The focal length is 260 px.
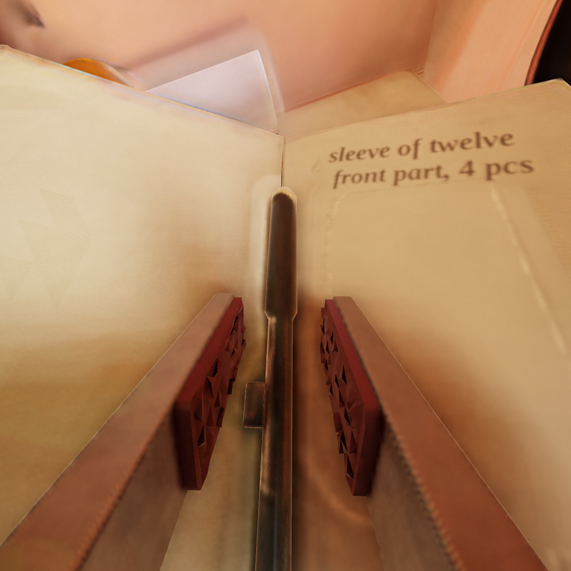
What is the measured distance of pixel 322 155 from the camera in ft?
0.445

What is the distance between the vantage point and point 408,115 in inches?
5.32

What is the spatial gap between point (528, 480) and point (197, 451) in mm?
77

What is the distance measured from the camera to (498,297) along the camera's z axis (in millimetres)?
84

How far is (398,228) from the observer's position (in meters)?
0.105

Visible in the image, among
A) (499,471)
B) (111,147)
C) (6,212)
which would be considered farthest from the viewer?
(111,147)

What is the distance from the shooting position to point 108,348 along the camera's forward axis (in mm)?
80

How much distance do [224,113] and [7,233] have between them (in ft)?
0.423

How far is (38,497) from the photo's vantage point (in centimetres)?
6.1

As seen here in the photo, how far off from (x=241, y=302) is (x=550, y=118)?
0.155 meters

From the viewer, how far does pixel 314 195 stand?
0.408 feet

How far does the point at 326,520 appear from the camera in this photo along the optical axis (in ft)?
0.217

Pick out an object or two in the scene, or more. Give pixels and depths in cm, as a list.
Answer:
- black pen [276, 390]: 7.6 cm

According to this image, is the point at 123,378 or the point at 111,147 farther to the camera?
the point at 111,147

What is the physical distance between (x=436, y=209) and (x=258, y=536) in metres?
0.121

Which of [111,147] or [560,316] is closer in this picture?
[560,316]

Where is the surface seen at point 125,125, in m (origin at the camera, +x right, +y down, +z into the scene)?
(-0.075, -0.076, 0.121)

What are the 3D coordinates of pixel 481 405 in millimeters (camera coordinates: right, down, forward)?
(53, 32, 71)
